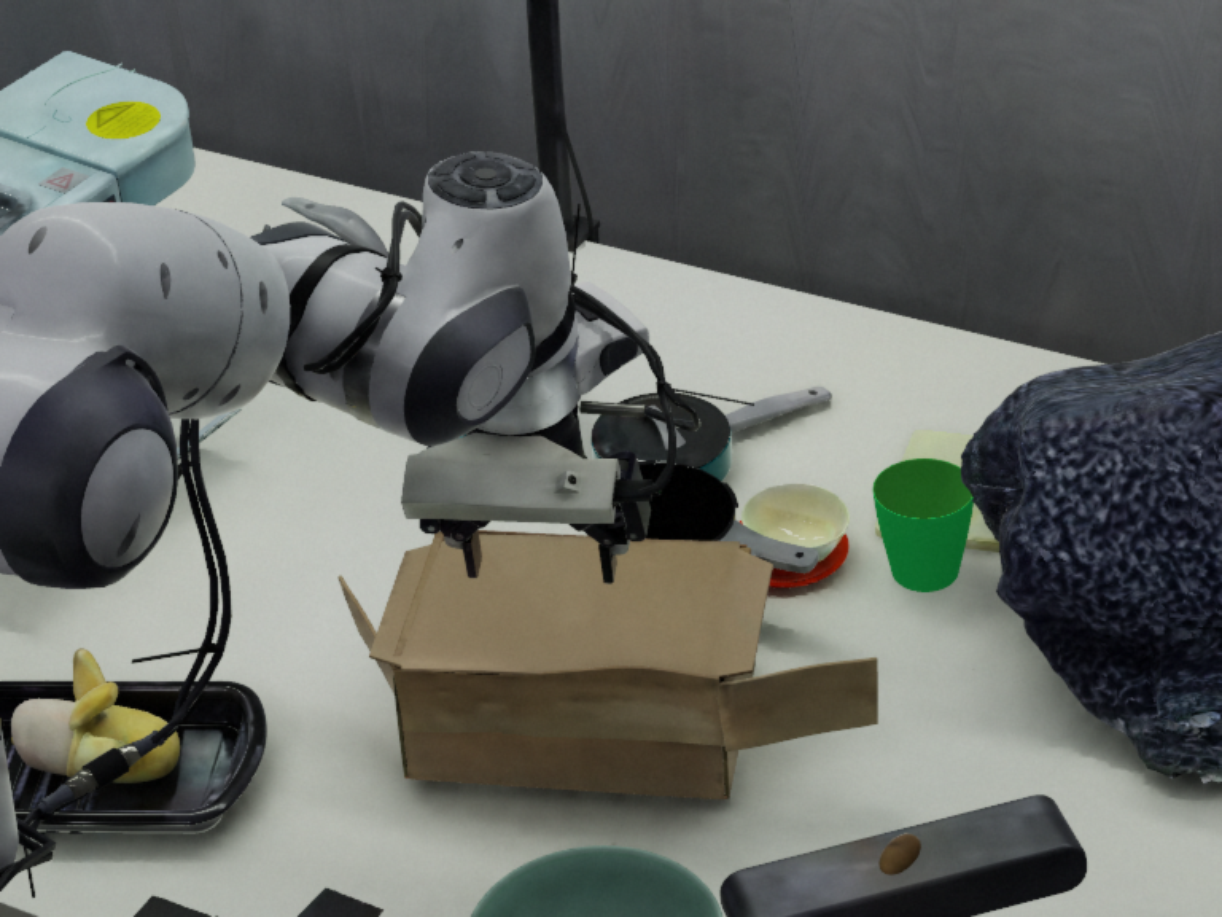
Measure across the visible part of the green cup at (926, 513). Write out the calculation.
Physical span ≈ 10.1 cm
Opposite edges: (912, 458), (945, 587)
Span in the image = √((945 − 912)² + (587 − 458)²) = 133 px
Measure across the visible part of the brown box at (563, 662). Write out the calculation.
Physical span ≈ 35.5 cm
Opposite edges: (369, 654), (878, 677)
Span in the image = √((878 − 369)² + (677 − 654)²) = 510 px
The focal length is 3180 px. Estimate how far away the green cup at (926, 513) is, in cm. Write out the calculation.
Depth = focal length × physical span ÷ span in the image = 3180 × 10.1 ÷ 133 = 241.5 cm
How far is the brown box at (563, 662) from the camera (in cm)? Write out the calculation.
Depth = focal length × physical span ÷ span in the image = 3180 × 35.5 ÷ 510 = 221.4 cm
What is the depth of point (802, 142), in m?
2.994
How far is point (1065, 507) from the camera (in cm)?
222.2
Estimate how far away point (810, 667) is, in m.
2.180
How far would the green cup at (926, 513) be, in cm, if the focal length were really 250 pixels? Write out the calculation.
Depth = focal length × physical span ÷ span in the image = 250 × 10.1 ÷ 133 = 19.0 cm
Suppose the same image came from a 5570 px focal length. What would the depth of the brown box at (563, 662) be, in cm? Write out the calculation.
Depth = focal length × physical span ÷ span in the image = 5570 × 35.5 ÷ 510 = 387.7 cm
